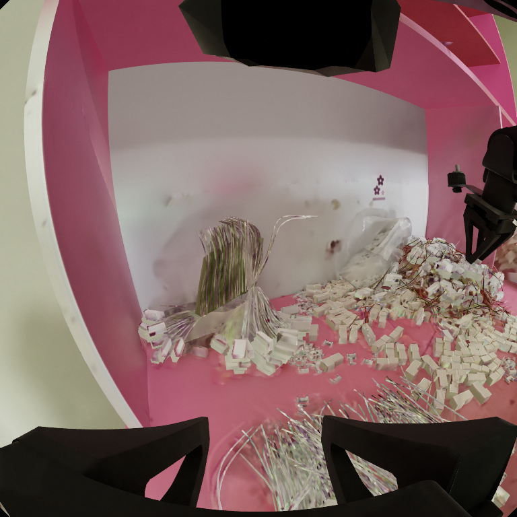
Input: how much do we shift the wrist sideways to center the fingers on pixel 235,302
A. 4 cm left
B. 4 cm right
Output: A
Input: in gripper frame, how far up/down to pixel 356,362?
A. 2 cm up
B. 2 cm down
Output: B
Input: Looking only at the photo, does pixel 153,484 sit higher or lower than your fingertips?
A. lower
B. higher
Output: A
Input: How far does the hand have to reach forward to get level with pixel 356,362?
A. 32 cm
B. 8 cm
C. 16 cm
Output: C
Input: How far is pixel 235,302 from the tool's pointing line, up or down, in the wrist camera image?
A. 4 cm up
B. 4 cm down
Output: A
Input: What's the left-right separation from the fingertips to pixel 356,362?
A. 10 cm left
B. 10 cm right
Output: B
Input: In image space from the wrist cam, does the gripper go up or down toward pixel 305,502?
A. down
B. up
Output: A
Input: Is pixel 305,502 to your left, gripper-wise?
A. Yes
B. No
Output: B
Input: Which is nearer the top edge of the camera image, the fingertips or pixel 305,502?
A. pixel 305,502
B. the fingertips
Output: B
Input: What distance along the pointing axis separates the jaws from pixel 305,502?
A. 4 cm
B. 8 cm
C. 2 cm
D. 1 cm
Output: C
